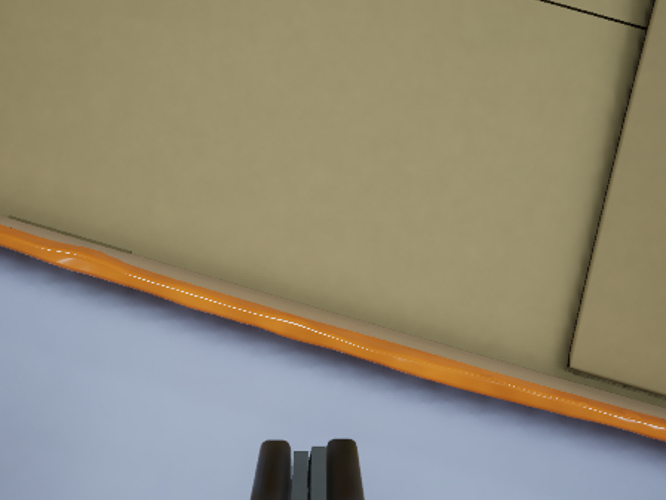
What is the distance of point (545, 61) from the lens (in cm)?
24.7

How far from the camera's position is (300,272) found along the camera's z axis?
239 millimetres

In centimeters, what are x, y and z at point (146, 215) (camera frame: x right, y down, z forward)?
(-6.2, -1.1, 23.9)

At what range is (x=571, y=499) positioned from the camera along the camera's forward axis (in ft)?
0.781

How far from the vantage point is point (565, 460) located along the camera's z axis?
23.9 cm

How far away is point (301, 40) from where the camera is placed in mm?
246

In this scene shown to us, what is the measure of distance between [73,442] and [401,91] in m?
0.160

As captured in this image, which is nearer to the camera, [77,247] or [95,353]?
[77,247]

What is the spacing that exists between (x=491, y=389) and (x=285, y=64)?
0.126m

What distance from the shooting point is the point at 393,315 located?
23.9cm

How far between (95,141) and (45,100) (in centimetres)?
2.2

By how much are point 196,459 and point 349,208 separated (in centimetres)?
9.7

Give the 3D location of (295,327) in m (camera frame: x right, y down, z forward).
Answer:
(-0.011, 0.022, 0.208)

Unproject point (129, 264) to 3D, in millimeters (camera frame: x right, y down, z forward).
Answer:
(-61, 4, 215)

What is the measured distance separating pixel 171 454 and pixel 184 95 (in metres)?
0.120

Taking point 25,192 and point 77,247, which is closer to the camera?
point 77,247

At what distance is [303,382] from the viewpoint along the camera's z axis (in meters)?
0.240

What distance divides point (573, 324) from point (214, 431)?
0.406 feet

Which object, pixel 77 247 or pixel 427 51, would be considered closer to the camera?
pixel 77 247

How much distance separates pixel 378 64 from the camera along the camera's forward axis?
246mm

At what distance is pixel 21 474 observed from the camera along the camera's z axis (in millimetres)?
234
